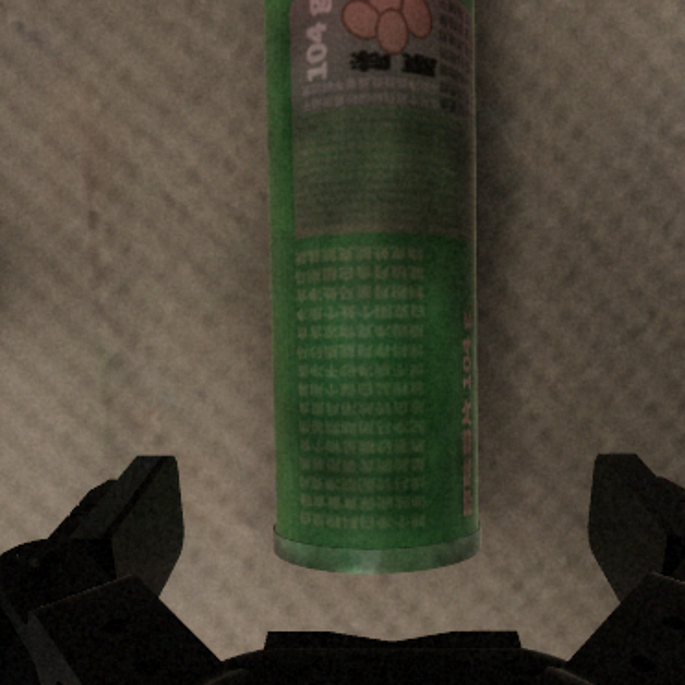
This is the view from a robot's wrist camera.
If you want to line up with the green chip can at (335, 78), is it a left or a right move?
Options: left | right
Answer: left
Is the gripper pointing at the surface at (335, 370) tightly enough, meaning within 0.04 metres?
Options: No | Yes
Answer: Yes
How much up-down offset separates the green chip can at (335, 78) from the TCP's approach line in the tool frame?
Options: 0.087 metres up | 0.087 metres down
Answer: 0.087 metres up
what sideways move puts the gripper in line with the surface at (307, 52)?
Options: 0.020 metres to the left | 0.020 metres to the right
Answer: 0.020 metres to the left
